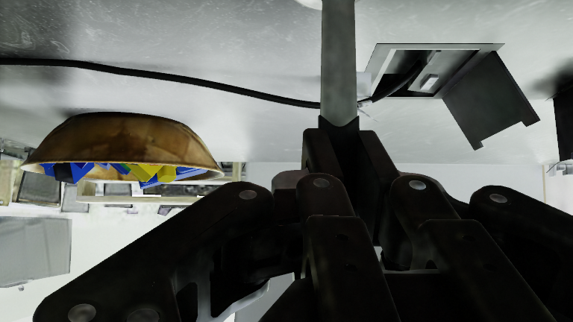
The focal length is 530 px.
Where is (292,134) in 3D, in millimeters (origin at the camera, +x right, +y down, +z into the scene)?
(11, -52, 1044)

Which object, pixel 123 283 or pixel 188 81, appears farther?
pixel 188 81

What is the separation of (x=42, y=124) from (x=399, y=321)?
100.9cm

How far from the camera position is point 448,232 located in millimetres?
104

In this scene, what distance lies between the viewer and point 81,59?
1.948 ft

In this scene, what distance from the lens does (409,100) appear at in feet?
2.49

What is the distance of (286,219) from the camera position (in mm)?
124

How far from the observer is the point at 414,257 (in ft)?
0.38

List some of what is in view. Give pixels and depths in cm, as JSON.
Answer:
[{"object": "black cable", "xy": [227, 88], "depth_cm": 61.4}, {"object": "brown bowl", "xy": [182, 145], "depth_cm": 85.9}, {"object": "black rectangular panel", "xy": [498, 98], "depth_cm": 58.6}]

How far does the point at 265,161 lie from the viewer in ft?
4.78

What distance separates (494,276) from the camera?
9.2 cm

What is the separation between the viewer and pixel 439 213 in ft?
0.39

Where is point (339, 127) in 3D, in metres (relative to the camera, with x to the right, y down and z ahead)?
(0.017, -0.011, 0.169)

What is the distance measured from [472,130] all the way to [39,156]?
25.17 inches

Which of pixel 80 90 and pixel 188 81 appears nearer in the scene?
pixel 188 81

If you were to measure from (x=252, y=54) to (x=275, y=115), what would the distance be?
11.82 inches

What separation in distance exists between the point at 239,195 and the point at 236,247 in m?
0.01

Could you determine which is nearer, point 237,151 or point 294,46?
point 294,46
